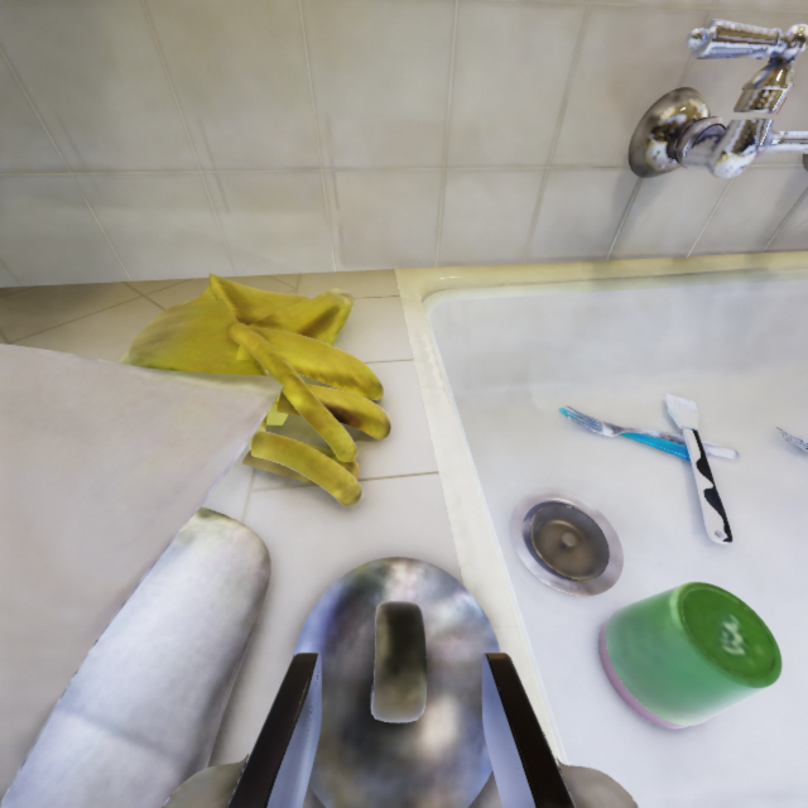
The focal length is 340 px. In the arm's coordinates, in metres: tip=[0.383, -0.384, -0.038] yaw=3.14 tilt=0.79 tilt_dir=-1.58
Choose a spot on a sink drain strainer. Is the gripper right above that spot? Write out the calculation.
Sink drain strainer: pixel (559, 543)
Where the gripper would land: (402, 685)
Error right in the image ≈ 0.174 m
Error up in the image ≈ 0.147 m
Image right, in the arm's axes = (cos(yaw), sin(yaw)) = (cos(3.14), sin(3.14)) = (-1.000, 0.002)
Image up, in the arm's axes = (-sin(yaw), cos(yaw)) = (-0.002, -1.000)
Move = error right × image right + error up × image up = 0.174 × (-1.000, 0.002) + 0.147 × (-0.002, -1.000) = (-0.174, -0.147) m
Goal = tip + move = (0.383, -0.384) + (-0.174, -0.147) = (0.209, -0.531) m
Length of the move = √((-0.174)² + (-0.147)²) = 0.228 m
Lined up (within 0.02 m)? 0.228 ≥ 0.02, so no
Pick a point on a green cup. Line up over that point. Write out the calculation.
Green cup: pixel (676, 672)
Where the gripper would land: (402, 685)
Error right in the image ≈ 0.177 m
Error up in the image ≈ 0.022 m
Image right, in the arm's axes = (cos(yaw), sin(yaw)) = (cos(3.14), sin(3.14)) = (-1.000, 0.002)
Image up, in the arm's axes = (-sin(yaw), cos(yaw)) = (-0.002, -1.000)
Move = error right × image right + error up × image up = 0.177 × (-1.000, 0.002) + 0.022 × (-0.002, -1.000) = (-0.177, -0.022) m
Goal = tip + move = (0.383, -0.384) + (-0.177, -0.022) = (0.206, -0.406) m
Length of the move = √((-0.177)² + (-0.022)²) = 0.178 m
Lined up already (within 0.02 m)? 0.178 ≥ 0.02, so no
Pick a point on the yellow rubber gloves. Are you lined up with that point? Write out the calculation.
Yellow rubber gloves: pixel (256, 328)
Where the gripper would land: (402, 685)
Error right in the image ≈ -0.098 m
Error up in the image ≈ 0.186 m
Image right, in the arm's axes = (cos(yaw), sin(yaw)) = (cos(3.14), sin(3.14)) = (-1.000, 0.002)
Image up, in the arm's axes = (-sin(yaw), cos(yaw)) = (-0.002, -1.000)
Move = error right × image right + error up × image up = -0.098 × (-1.000, 0.002) + 0.186 × (-0.002, -1.000) = (0.098, -0.186) m
Goal = tip + move = (0.383, -0.384) + (0.098, -0.186) = (0.481, -0.570) m
Length of the move = √(0.098² + (-0.186)²) = 0.210 m
Lined up (within 0.02 m)? 0.210 ≥ 0.02, so no
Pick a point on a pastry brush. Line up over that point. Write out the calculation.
Pastry brush: pixel (711, 515)
Where the gripper would land: (402, 685)
Error right in the image ≈ 0.322 m
Error up in the image ≈ 0.159 m
Image right, in the arm's axes = (cos(yaw), sin(yaw)) = (cos(3.14), sin(3.14)) = (-1.000, 0.002)
Image up, in the arm's axes = (-sin(yaw), cos(yaw)) = (-0.002, -1.000)
Move = error right × image right + error up × image up = 0.322 × (-1.000, 0.002) + 0.159 × (-0.002, -1.000) = (-0.322, -0.158) m
Goal = tip + move = (0.383, -0.384) + (-0.322, -0.158) = (0.061, -0.542) m
Length of the move = √((-0.322)² + (-0.158)²) = 0.359 m
Lined up already (within 0.02 m)? 0.359 ≥ 0.02, so no
